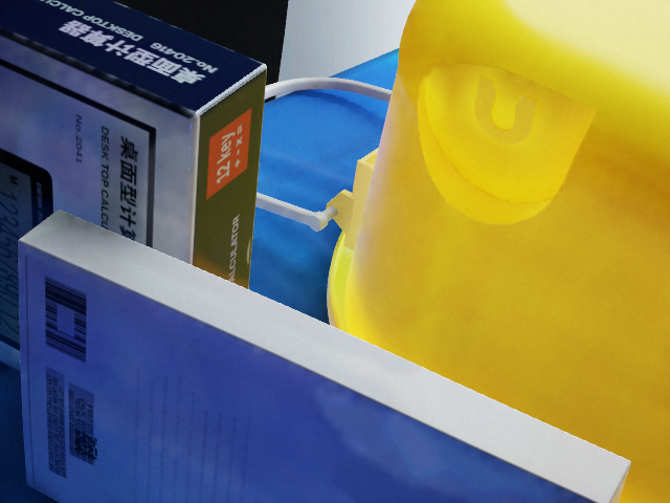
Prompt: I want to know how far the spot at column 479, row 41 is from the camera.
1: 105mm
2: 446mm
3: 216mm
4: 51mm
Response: 2

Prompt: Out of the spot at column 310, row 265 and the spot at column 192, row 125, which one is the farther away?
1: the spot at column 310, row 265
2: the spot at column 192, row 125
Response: 1

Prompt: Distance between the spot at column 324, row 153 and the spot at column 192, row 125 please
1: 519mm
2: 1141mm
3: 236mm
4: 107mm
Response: 3

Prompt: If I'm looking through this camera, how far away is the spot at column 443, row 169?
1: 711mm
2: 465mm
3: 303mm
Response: 2

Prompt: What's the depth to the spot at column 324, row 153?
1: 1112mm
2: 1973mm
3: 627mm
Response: 3

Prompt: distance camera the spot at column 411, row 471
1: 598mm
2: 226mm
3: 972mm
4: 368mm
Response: 4

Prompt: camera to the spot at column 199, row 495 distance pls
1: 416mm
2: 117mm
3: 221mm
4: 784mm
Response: 1

